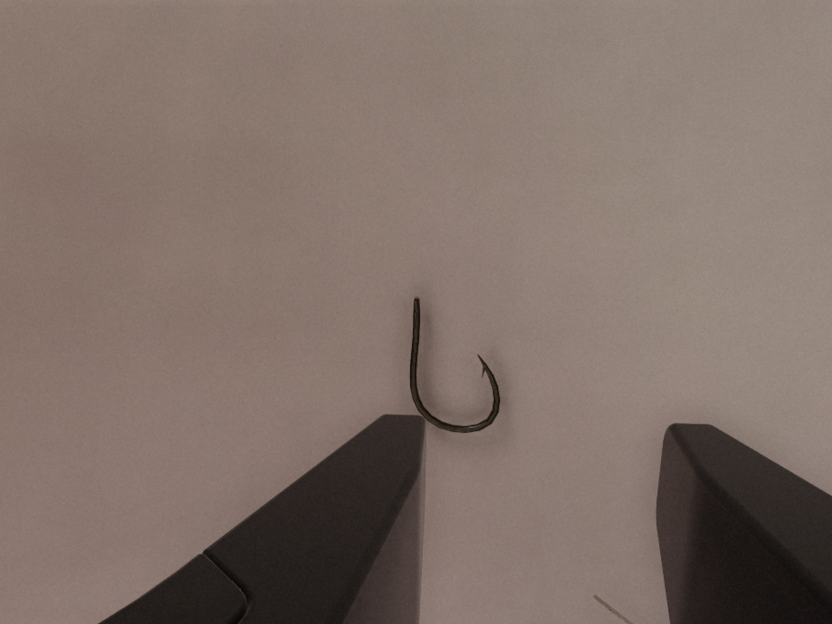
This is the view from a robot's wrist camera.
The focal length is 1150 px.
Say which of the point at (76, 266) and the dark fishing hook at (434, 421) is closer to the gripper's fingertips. The dark fishing hook at (434, 421).
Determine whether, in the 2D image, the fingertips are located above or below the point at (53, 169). Below.
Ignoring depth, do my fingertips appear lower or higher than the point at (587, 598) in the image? Higher.
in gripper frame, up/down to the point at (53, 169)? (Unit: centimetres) 2.0 centimeters up.
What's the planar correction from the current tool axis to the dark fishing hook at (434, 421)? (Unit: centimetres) 1.1 centimeters left, 1.0 centimeters down.
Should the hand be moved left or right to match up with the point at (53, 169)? Left.
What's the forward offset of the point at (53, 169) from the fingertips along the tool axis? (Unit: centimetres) 3.3 centimeters.
